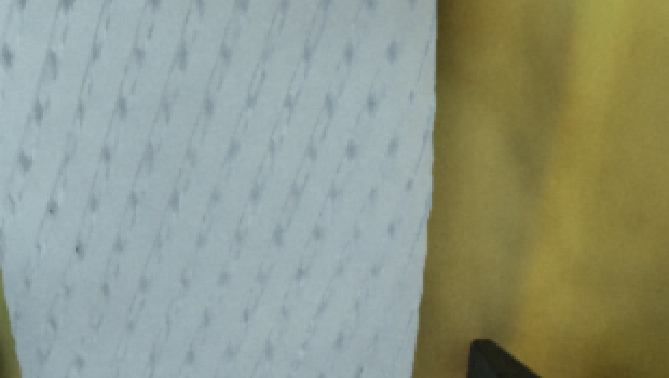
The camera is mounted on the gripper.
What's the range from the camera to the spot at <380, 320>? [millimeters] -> 142 mm
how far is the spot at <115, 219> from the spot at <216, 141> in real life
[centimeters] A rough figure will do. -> 2 cm
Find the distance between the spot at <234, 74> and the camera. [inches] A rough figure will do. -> 5 in
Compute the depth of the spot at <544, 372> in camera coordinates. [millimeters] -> 147 mm
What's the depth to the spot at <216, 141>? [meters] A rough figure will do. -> 0.12 m
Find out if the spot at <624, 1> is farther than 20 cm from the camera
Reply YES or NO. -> NO
